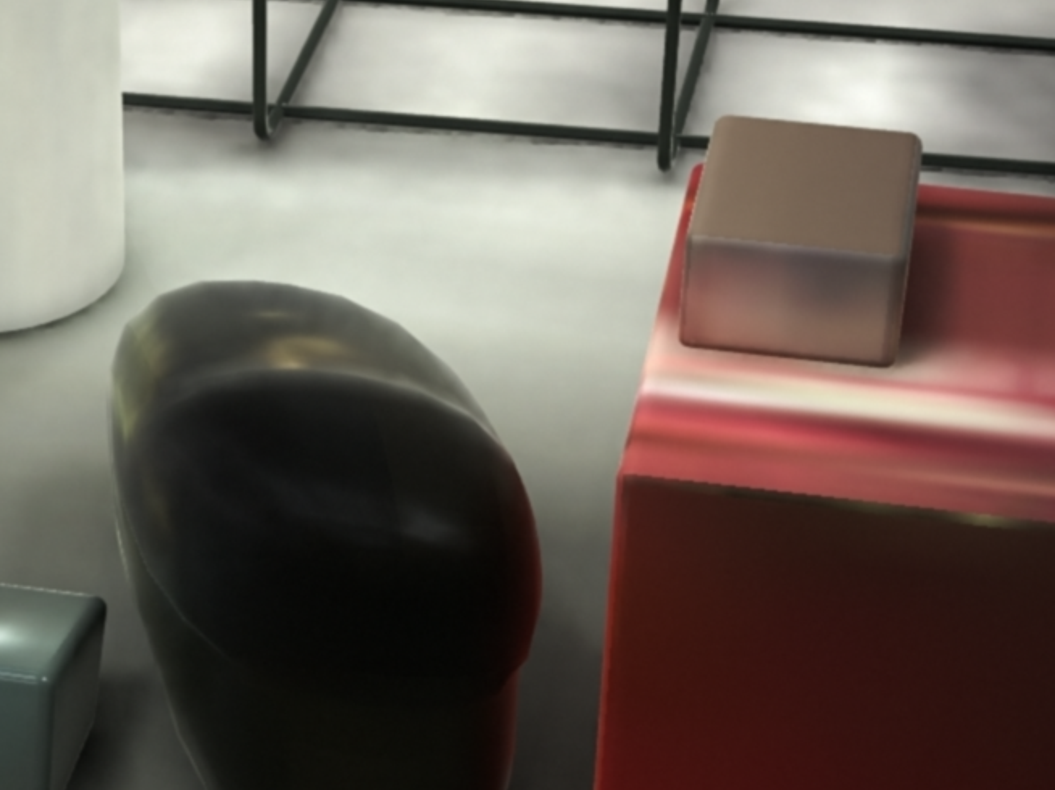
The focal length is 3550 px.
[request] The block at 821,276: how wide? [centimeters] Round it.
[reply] 3
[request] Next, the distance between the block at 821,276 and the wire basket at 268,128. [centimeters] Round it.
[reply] 24
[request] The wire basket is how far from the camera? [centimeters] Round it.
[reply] 71
